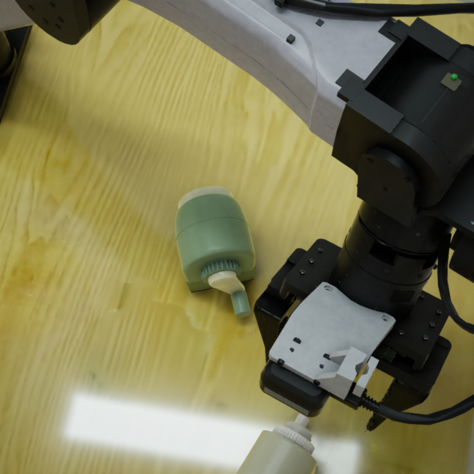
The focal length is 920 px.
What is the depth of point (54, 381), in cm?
78.2
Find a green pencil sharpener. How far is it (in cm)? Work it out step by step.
Position in the image: (224, 229)
Edges: (180, 261), (253, 246)
Span in the image = √((253 - 180)² + (261 - 246)²) = 75 px
Actual span ≈ 6.2 cm
Distance = focal length × actual span / span in the image = 920 × 6.2 / 75 = 76.1 cm
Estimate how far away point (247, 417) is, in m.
0.763
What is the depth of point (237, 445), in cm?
75.4
